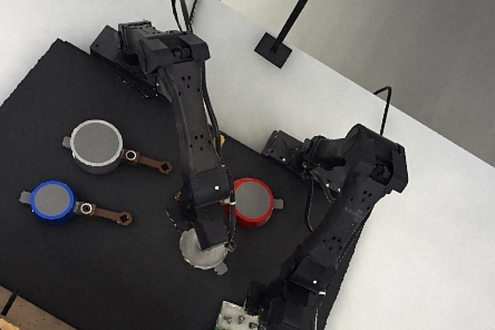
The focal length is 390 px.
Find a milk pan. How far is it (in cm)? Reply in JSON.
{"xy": [47, 206], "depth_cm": 87.7}
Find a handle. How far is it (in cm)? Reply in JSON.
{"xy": [136, 161], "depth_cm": 97.1}
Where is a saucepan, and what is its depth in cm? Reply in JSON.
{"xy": [90, 147], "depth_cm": 92.3}
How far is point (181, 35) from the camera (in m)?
0.687
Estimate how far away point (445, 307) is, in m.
1.161
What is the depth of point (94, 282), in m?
0.913
